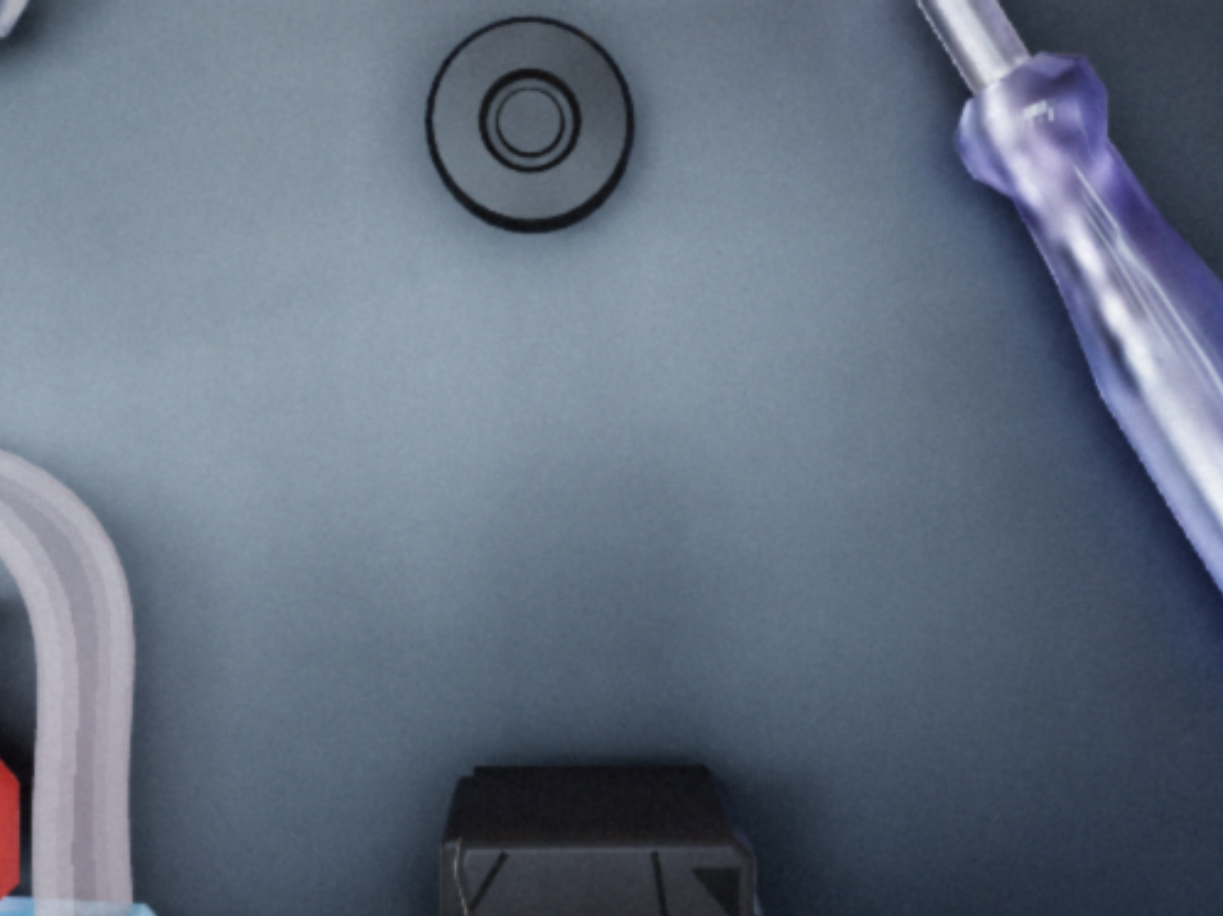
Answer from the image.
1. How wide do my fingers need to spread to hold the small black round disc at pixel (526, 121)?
2.0 centimeters
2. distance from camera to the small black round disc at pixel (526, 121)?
12.4 centimeters
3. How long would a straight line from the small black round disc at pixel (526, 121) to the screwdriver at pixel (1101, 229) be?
5.5 centimeters
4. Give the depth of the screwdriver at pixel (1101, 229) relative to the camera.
11.8 centimeters
